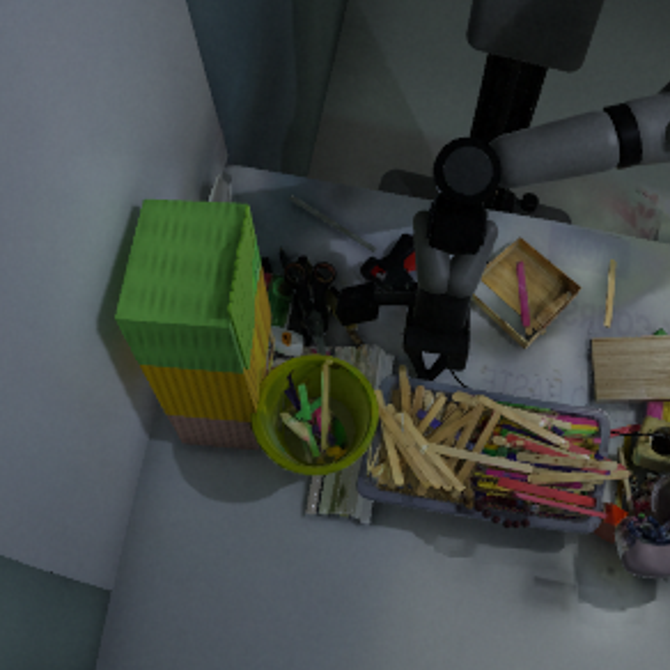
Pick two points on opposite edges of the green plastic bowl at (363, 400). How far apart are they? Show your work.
Physical size ≈ 12.8 cm
Edges: (250, 414), (378, 414)
Size in pixels = 378 − 250 = 128 px
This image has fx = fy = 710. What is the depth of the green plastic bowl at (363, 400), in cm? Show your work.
Distance from the camera = focal length × physical size ÷ size in pixels = 710 × 12.8 ÷ 128 = 71.0 cm
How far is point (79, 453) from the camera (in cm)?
57.3
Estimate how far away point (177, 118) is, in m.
0.74
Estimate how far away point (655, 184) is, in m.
1.92
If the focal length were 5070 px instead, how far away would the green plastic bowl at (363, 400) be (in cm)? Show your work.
Distance from the camera = focal length × physical size ÷ size in pixels = 5070 × 12.8 ÷ 128 = 507.0 cm
